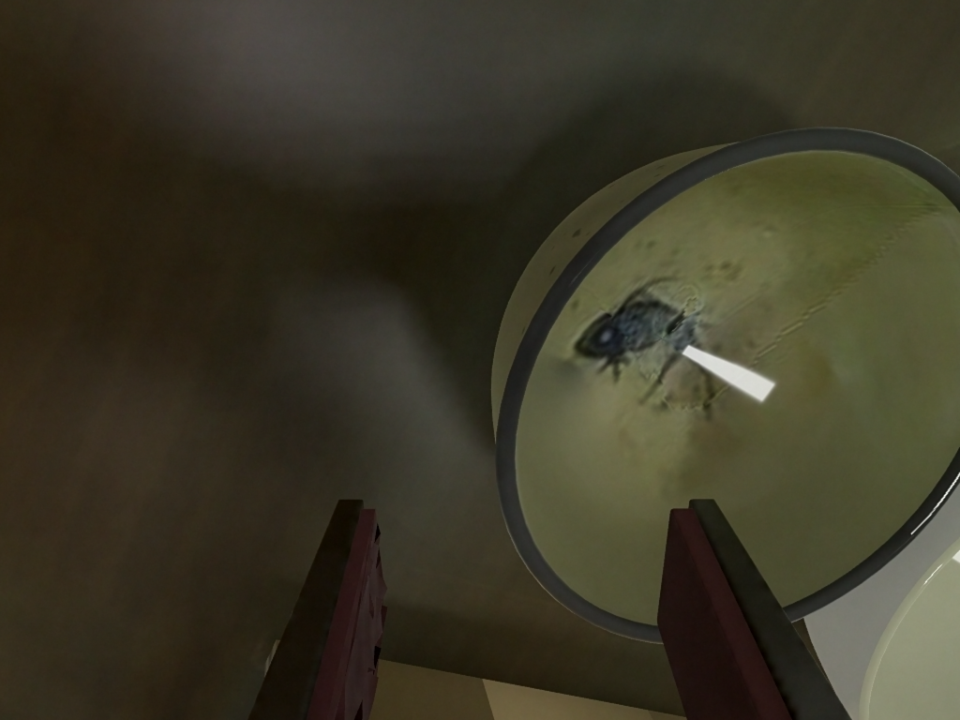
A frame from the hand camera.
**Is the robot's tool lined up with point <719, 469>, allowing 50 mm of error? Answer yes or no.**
No

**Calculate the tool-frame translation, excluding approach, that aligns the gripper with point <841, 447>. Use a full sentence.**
To center point <841, 447> on the tool axis, the gripper moves 87 mm to the right and 24 mm down.

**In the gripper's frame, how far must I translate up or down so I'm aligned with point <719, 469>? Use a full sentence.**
In the gripper's frame, the vertical correction needed to align with point <719, 469> is 34 mm down.

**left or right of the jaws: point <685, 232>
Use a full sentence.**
In this image, point <685, 232> sits on the gripper's right.

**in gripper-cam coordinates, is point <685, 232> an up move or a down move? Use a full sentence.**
For the fingers to point right at point <685, 232>, the wrist-cam view says move up.

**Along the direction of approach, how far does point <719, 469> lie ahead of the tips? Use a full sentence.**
To be level with point <719, 469>, the gripper must still advance 82 mm.

